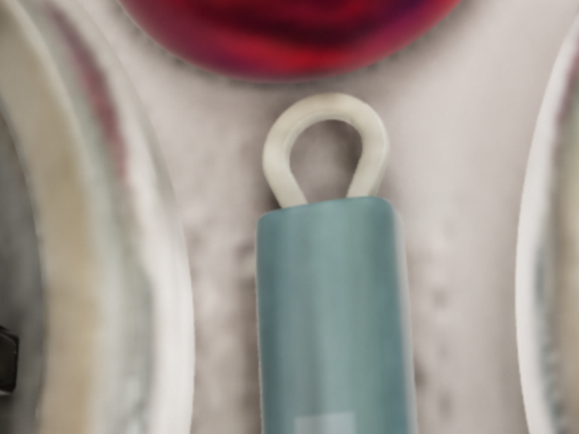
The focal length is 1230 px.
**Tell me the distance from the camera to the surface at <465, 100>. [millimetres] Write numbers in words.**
One hundred twenty-six millimetres

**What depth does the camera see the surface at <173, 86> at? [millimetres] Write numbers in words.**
One hundred thirty-six millimetres

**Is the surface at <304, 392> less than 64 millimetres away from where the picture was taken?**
Nope

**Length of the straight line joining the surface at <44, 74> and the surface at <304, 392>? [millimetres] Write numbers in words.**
Forty-three millimetres

